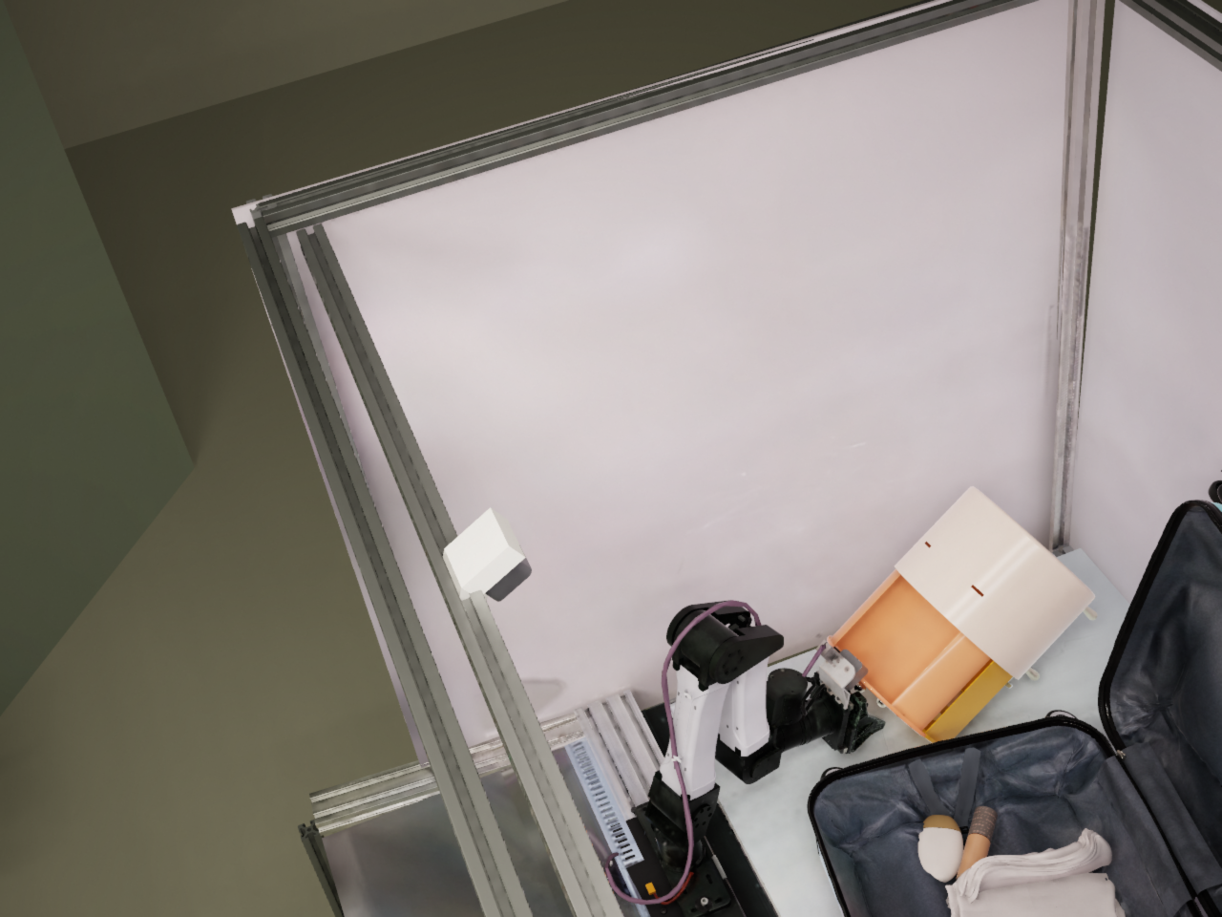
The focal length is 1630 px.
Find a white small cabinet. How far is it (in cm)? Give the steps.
Pixel: (947, 622)
Endpoints: (886, 705), (1041, 543)
Apparent size = sqrt((1041 - 886)^2 + (705 - 543)^2) = 224 px
Physical size ≈ 32.2 cm
Distance from the camera = focal length * physical size / apparent size = 1630 * 32.2 / 224 = 234.3 cm
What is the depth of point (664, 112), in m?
1.859
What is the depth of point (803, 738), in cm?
227.5
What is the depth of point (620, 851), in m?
2.286
